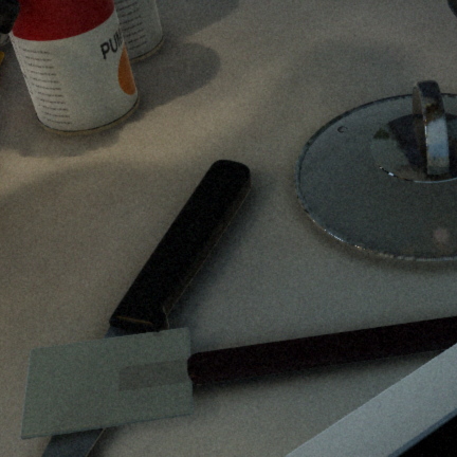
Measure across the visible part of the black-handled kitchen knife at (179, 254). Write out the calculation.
True size ~ 2.8 cm
Edges: (159, 242), (200, 267)
Apparent size = sqrt((200 - 159)**2 + (267 - 242)**2) = 48 px
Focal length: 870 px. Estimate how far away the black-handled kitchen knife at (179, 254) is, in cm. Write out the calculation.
Distance from the camera = focal length * true size / apparent size = 870 * 2.8 / 48 = 50.8 cm
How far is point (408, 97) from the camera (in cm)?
62.3
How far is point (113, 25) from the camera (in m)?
0.604
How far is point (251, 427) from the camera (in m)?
0.425
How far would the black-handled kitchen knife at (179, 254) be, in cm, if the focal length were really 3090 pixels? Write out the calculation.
Distance from the camera = focal length * true size / apparent size = 3090 * 2.8 / 48 = 180.2 cm
